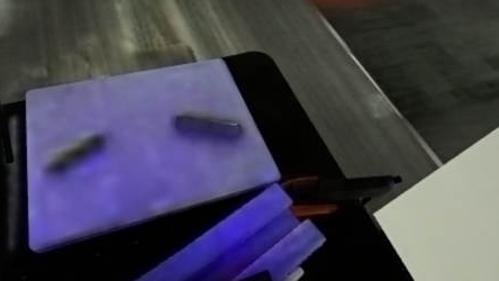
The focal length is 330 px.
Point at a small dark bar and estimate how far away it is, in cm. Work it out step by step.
Position in the image: (203, 126)
Opposite edges: (176, 121), (239, 131)
Size in pixels = √((239 − 176)² + (131 − 121)²) = 64 px
Actual size ≈ 5.6 cm
Depth = focal length × actual size ÷ size in pixels = 330 × 5.6 ÷ 64 = 28.9 cm
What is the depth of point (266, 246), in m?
0.205
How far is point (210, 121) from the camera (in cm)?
29.1
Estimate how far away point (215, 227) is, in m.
0.196
